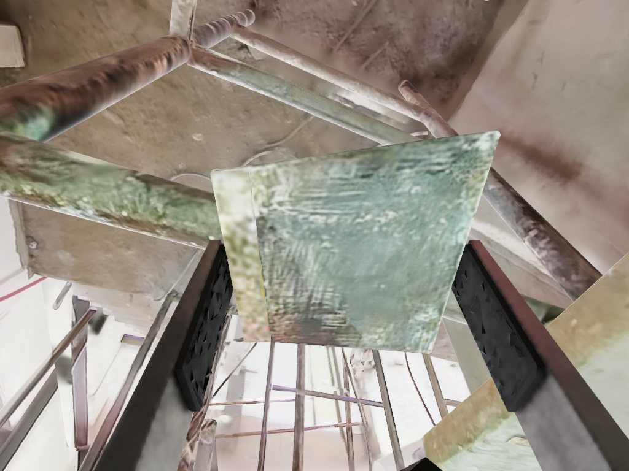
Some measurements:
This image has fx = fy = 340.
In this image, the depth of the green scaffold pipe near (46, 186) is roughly 20.7 cm.
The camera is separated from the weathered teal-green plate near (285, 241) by 12.2 cm.
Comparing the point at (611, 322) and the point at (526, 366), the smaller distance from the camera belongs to the point at (526, 366).
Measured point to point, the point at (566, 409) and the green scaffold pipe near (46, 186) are 26.3 cm apart.
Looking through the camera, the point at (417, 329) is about 15.0 cm away.
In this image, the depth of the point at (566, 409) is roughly 7.8 cm.
